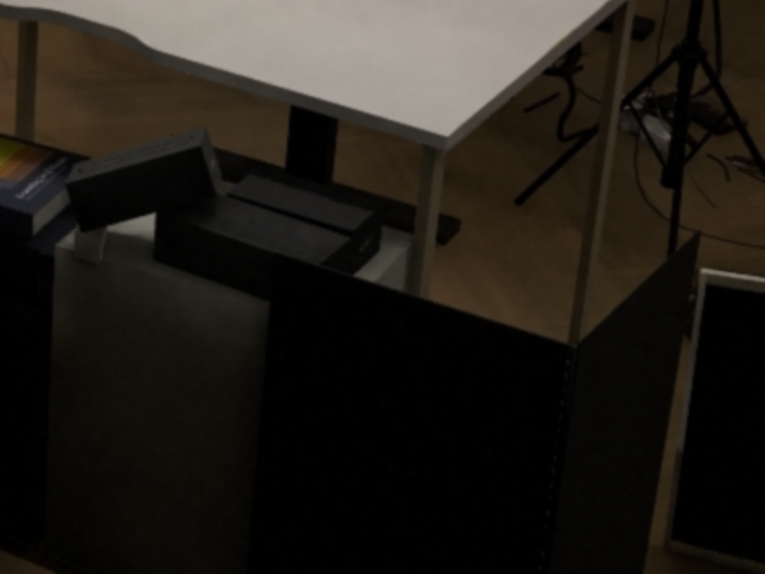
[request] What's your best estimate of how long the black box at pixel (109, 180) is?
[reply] Approximately 0.21 m
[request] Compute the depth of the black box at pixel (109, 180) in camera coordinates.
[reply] Approximately 3.93 m
